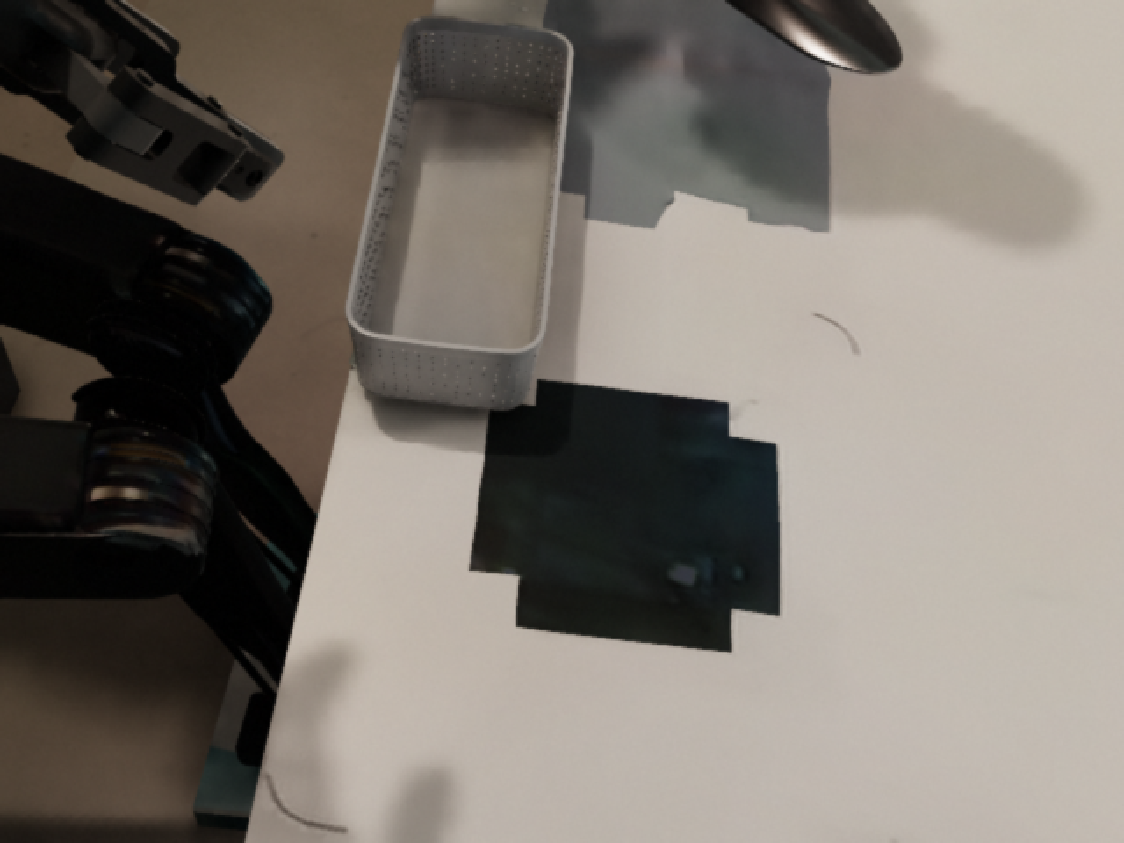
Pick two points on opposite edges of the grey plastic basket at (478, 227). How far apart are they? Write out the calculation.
Real size ~ 10.0 cm
Opposite edges: (368, 200), (556, 223)
Size in the image = sqrt((556 - 368)**2 + (223 - 200)**2) = 189 px
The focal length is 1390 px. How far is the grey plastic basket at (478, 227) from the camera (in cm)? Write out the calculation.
Depth = focal length * real size / size in the image = 1390 * 10.0 / 189 = 73.5 cm
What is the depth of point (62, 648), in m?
1.44
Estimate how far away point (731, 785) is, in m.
0.63
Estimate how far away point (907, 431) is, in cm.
75.3
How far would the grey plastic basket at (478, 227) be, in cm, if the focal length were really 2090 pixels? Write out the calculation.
Depth = focal length * real size / size in the image = 2090 * 10.0 / 189 = 110.6 cm
